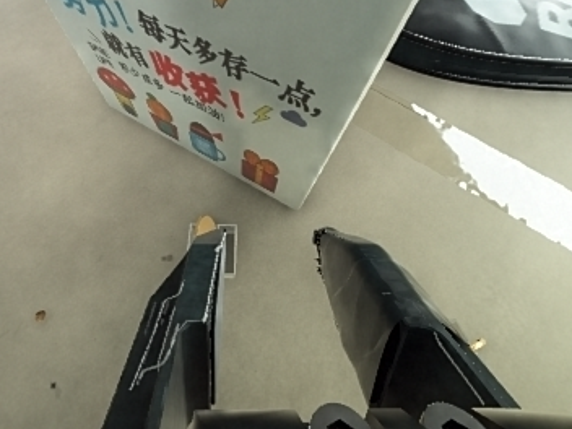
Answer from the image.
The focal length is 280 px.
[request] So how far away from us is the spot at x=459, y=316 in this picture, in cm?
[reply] 18.6 cm from the camera.
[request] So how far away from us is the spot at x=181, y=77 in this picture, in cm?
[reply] 12.3 cm from the camera.
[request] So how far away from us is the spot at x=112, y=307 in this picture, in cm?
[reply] 15.1 cm from the camera.
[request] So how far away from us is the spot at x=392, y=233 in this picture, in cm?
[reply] 19.7 cm from the camera.
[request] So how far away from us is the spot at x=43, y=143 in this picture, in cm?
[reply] 17.5 cm from the camera.
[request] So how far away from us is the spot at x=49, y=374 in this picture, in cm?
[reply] 13.6 cm from the camera.
